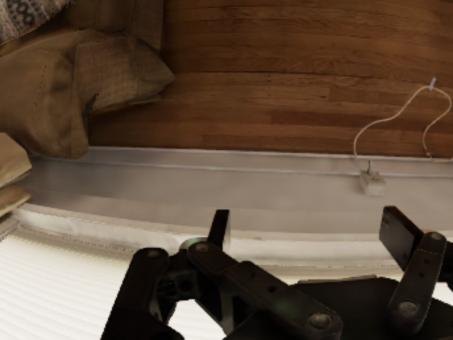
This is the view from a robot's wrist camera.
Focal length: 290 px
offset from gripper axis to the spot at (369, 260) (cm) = 16.0 right, 19.9 down
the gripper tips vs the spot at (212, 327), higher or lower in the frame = higher
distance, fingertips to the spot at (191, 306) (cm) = 26.7
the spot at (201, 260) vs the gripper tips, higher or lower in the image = lower
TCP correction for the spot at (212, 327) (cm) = 8.2 left, 20.8 down
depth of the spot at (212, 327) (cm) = 31.9
